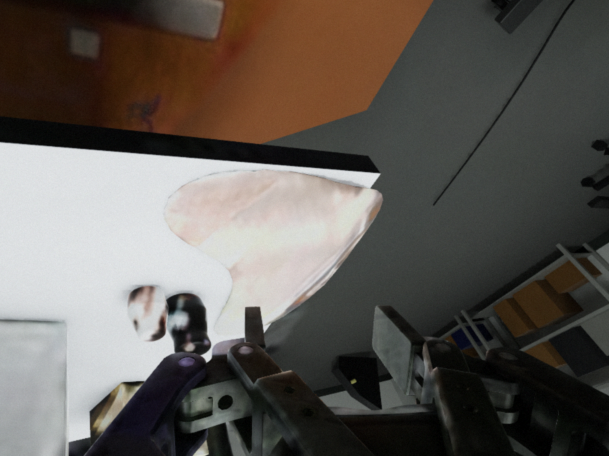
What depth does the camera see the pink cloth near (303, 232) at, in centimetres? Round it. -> 42cm
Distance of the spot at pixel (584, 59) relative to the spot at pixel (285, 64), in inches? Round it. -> 45in
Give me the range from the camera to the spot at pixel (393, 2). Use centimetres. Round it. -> 97cm
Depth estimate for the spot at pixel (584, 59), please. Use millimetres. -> 1440mm
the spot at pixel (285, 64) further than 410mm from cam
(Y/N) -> Y
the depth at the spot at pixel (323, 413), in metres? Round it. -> 0.08m
